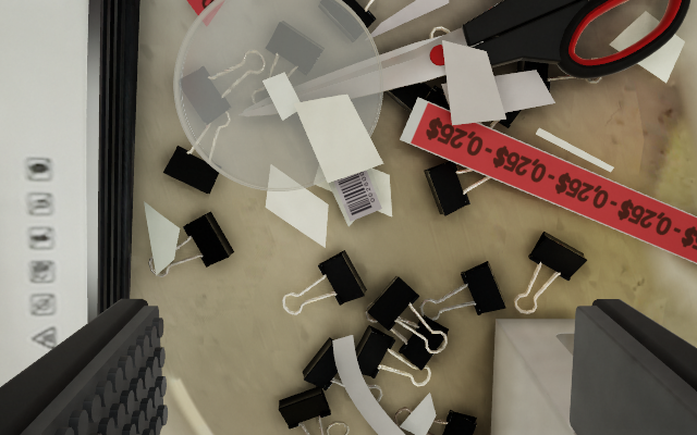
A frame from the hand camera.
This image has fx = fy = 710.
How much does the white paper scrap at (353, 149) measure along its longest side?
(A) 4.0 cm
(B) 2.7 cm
A
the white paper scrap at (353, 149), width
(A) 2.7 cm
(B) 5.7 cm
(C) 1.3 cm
A
